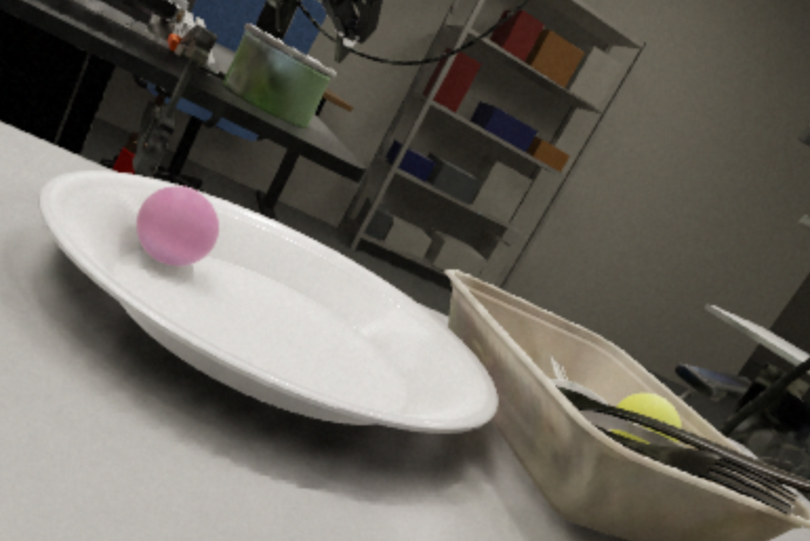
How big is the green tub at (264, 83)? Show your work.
True size ≈ 9.6 cm
Edge pixels: (233, 60), (319, 102)
Size in pixels = sqrt((319 - 233)^2 + (102 - 60)^2) = 96 px
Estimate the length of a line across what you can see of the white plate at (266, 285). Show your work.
True size ≈ 20.5 cm
Edge pixels: (40, 197), (487, 421)
Size in pixels = sqrt((487 - 40)^2 + (421 - 197)^2) = 500 px
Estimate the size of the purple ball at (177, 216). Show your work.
True size ≈ 4.0 cm
Edge pixels: (177, 185), (177, 267)
Size in pixels = 267 - 185 = 82 px
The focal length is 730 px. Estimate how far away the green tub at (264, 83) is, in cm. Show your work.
Distance = focal length * true size / size in pixels = 730 * 9.6 / 96 = 73.0 cm
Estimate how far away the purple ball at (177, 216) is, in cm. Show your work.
Distance = focal length * true size / size in pixels = 730 * 4.0 / 82 = 35.6 cm
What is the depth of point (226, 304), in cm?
36.1
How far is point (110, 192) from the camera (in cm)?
35.9
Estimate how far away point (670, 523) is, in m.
0.337
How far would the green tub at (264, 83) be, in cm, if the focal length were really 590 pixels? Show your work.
Distance = focal length * true size / size in pixels = 590 * 9.6 / 96 = 59.0 cm
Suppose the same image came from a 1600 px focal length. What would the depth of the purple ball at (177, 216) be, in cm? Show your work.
Distance = focal length * true size / size in pixels = 1600 * 4.0 / 82 = 78.0 cm
